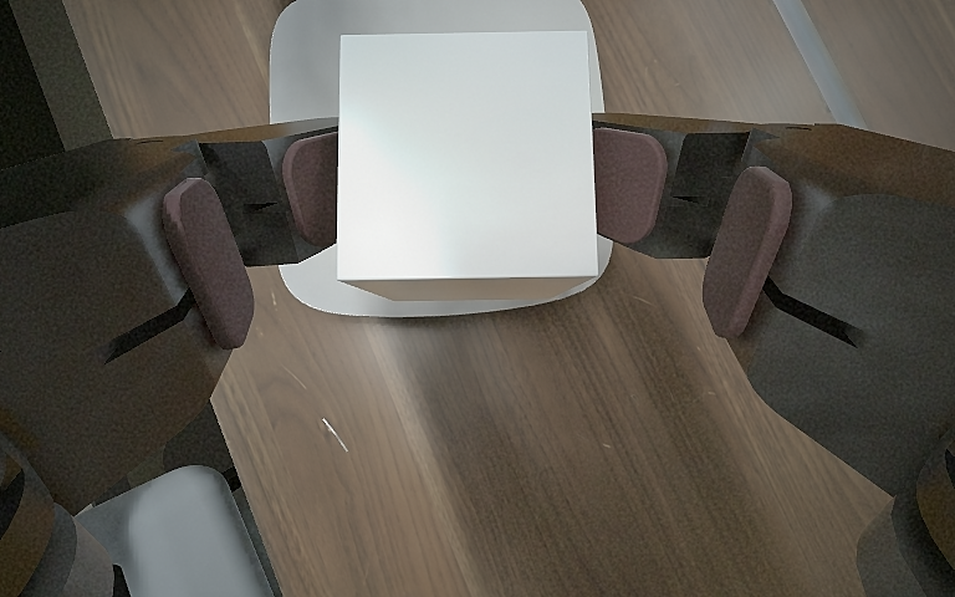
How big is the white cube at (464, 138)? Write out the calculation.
Actual size: about 7.5 cm
Opposite edges: (463, 32), (467, 299)
Size in pixels = sqrt((467 - 463)^2 + (299 - 32)^2) = 267 px
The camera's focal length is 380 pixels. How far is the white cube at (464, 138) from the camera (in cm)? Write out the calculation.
Depth = focal length * actual size / size in pixels = 380 * 7.5 / 267 = 10.7 cm
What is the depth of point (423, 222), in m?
0.097
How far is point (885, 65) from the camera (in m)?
0.268
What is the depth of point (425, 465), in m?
0.246
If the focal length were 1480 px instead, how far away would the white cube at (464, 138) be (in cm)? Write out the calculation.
Depth = focal length * actual size / size in pixels = 1480 * 7.5 / 267 = 41.6 cm
